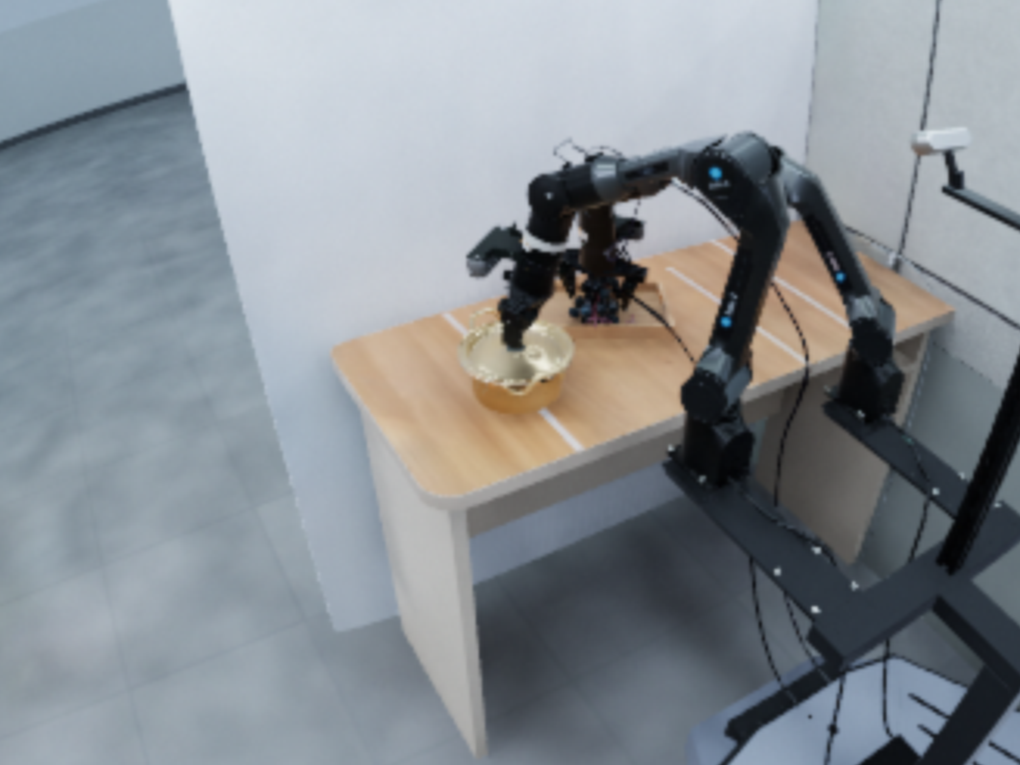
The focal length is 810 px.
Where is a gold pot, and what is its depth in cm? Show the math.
Location: (545, 384)
Edges: (473, 389), (562, 386)
Size in the image = sqrt((562 - 473)^2 + (389 - 386)^2) = 89 px
True size ≈ 12.8 cm
Depth = focal length * true size / size in the image = 810 * 12.8 / 89 = 116.5 cm
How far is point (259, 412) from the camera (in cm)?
251.5
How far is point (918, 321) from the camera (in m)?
1.28
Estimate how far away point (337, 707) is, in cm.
167.5
